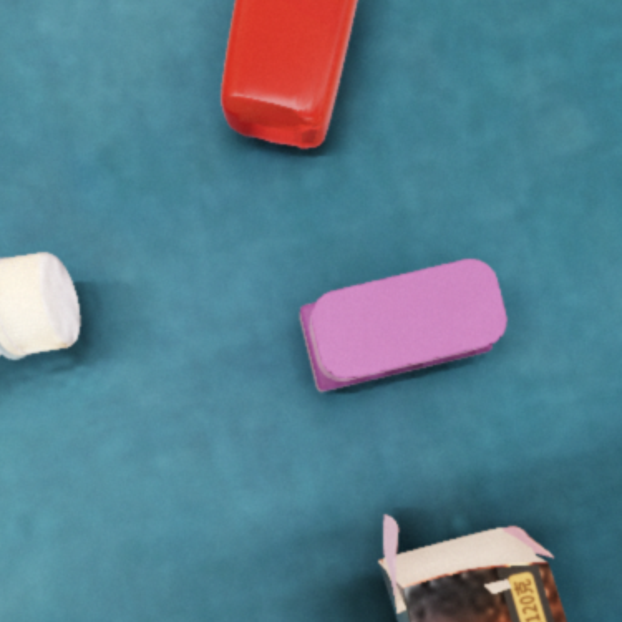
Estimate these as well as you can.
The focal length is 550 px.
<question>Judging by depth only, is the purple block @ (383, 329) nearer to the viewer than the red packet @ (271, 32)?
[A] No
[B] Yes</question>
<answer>B</answer>
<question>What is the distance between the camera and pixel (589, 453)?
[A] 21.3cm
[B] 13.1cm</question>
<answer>A</answer>
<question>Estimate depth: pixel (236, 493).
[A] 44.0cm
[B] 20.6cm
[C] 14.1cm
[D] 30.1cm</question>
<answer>B</answer>
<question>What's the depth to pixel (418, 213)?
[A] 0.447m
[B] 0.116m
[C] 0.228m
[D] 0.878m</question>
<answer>C</answer>
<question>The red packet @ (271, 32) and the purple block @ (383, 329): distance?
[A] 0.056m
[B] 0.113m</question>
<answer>B</answer>
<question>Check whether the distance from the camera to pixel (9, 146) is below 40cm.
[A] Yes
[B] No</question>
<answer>A</answer>
